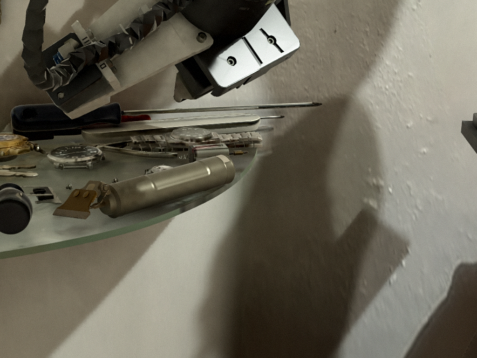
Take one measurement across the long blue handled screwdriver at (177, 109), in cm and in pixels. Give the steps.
Real span ≈ 28.9 cm
Edges: (11, 119), (319, 102)
Apparent span = √((319 - 11)² + (119 - 102)²) = 308 px
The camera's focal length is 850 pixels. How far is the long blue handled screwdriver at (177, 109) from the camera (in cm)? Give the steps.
Distance from the camera = focal length · real span / apparent span = 850 · 28.9 / 308 = 79.8 cm
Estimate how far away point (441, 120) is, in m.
0.917
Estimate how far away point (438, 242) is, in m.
0.972
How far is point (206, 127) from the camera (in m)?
0.772
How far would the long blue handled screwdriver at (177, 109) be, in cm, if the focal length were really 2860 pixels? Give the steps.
Distance from the camera = focal length · real span / apparent span = 2860 · 28.9 / 308 = 268.4 cm
